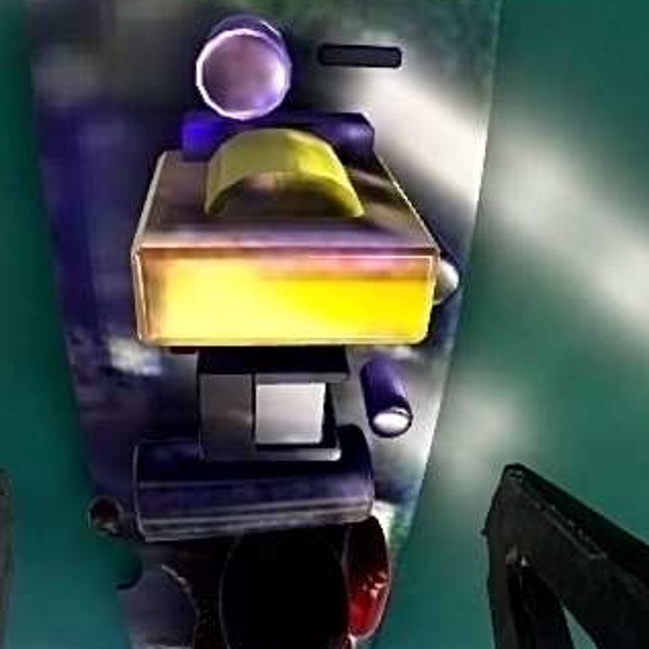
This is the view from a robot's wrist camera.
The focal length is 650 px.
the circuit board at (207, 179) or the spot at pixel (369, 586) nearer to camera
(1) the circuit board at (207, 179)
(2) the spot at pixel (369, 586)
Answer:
1
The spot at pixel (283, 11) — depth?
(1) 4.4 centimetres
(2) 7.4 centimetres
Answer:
2
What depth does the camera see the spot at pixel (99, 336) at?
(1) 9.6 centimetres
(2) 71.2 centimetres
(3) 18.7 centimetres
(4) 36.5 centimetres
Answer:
1
